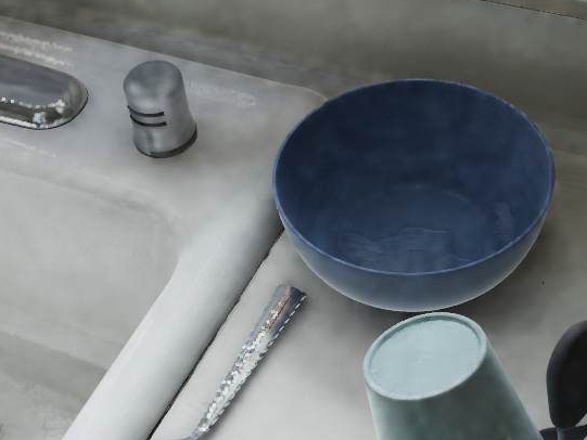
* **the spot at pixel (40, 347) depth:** 96.6 cm
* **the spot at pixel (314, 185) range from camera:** 78.6 cm
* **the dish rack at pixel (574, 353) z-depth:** 54.2 cm
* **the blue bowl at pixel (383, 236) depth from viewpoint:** 77.4 cm
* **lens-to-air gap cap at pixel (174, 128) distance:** 83.0 cm
